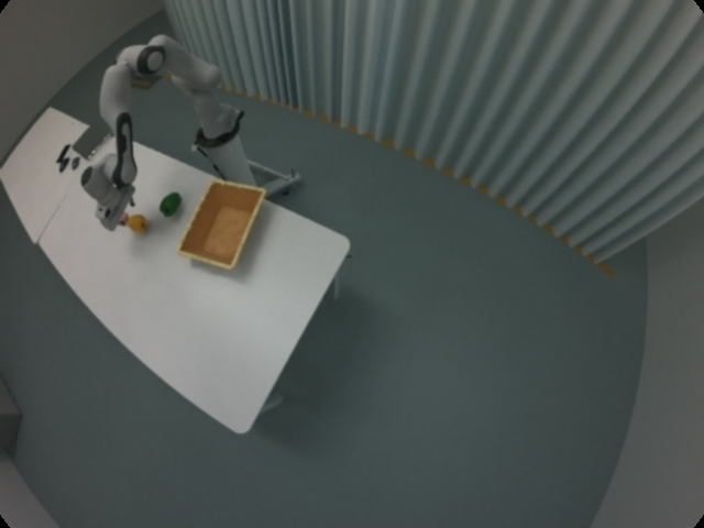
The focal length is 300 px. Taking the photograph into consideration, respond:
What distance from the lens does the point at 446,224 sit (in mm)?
2004

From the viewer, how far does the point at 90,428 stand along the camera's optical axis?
1314mm

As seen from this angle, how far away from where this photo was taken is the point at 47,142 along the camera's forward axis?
1284 millimetres

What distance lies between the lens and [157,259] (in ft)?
3.364

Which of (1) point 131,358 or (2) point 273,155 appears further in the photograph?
(2) point 273,155

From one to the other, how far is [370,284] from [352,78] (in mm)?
1447

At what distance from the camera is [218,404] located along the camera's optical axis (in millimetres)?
858

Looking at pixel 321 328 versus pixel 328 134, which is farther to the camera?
pixel 328 134

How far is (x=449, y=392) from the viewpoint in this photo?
1607 mm

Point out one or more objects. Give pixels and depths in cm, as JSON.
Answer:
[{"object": "rectangular basket", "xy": [212, 229], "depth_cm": 107.8}]

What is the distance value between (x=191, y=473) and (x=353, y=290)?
61.95 inches

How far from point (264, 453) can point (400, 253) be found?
150.1 cm

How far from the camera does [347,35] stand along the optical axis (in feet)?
4.861

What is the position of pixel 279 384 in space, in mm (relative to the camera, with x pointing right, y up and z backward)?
(-413, -691, -1580)

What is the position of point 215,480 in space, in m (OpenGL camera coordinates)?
(-0.824, -1.300, -1.328)

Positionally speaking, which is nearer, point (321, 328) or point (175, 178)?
point (175, 178)

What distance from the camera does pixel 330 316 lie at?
1.741m

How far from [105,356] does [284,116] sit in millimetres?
2390
